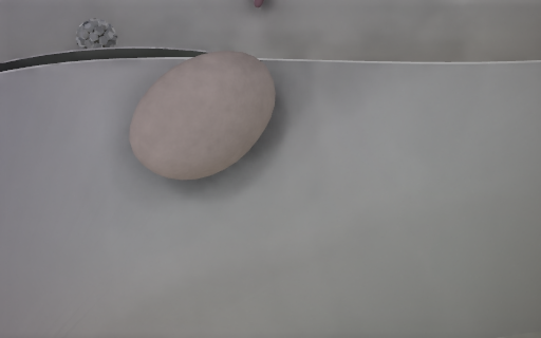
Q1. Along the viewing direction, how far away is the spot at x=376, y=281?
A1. Roughly 21.9 cm

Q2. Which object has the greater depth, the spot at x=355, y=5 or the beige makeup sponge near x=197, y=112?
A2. The spot at x=355, y=5

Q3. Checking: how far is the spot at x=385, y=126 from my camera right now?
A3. Roughly 22.2 cm

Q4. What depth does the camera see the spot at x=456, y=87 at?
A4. Roughly 22.5 cm

